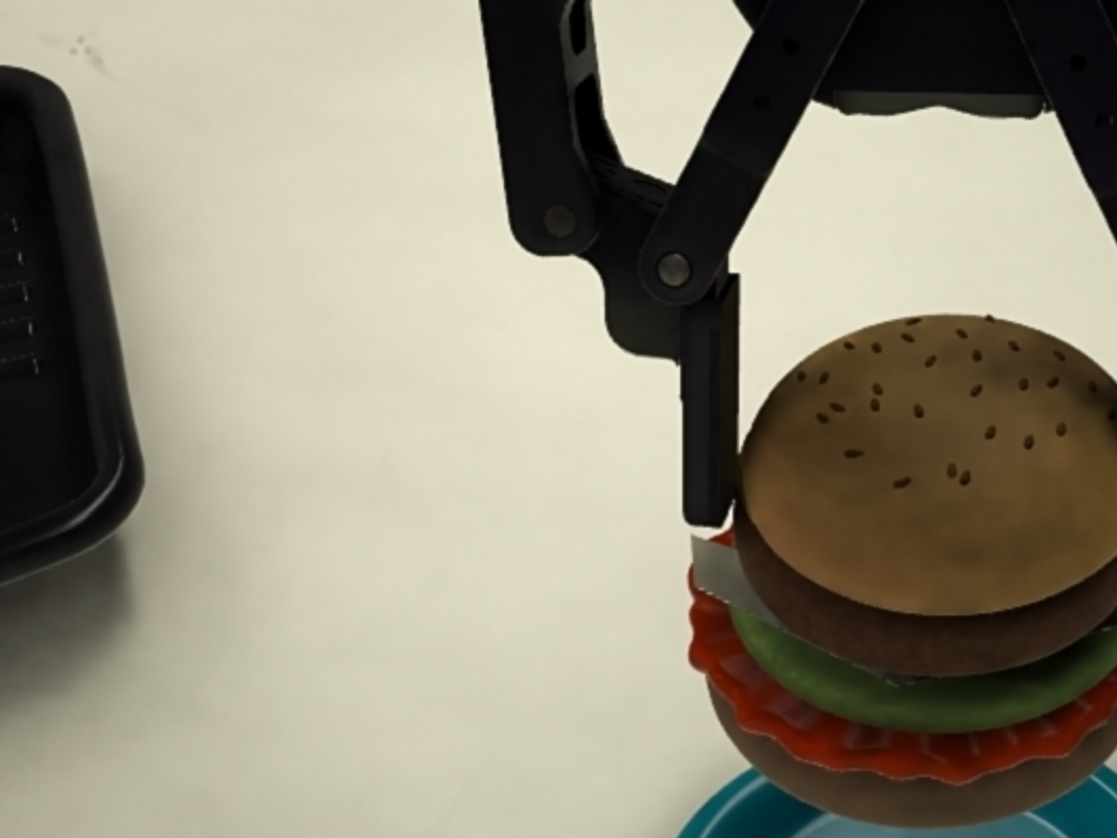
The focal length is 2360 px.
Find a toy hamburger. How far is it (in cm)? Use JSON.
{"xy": [908, 681], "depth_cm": 37.4}
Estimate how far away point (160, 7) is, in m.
0.760
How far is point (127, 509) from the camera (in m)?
0.525
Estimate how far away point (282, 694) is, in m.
0.517
